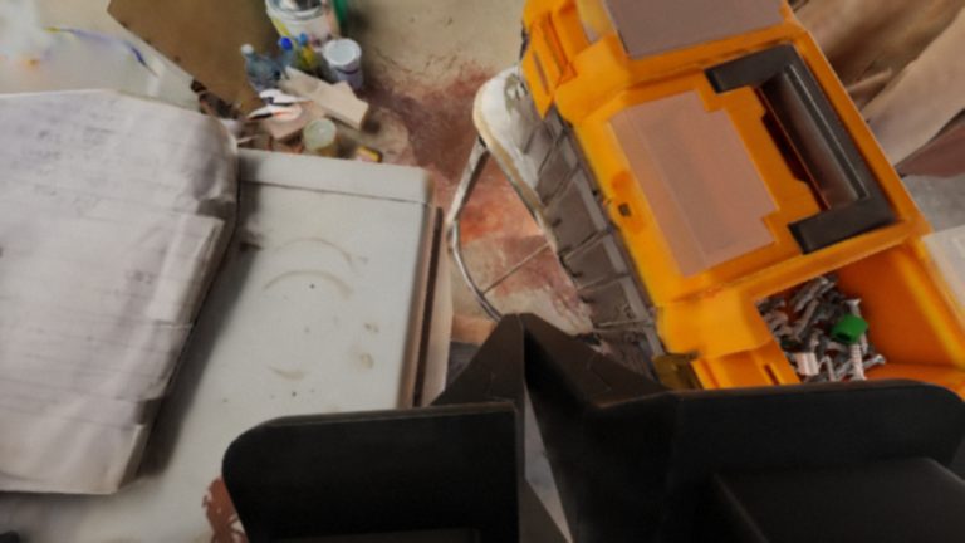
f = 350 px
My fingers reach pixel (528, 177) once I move 5.3 centimeters to the right, 1.6 centimeters up and 35.1 centimeters forward.
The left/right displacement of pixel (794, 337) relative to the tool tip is 23.1 centimeters to the right.
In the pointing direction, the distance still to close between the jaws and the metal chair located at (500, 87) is 41.6 centimeters.
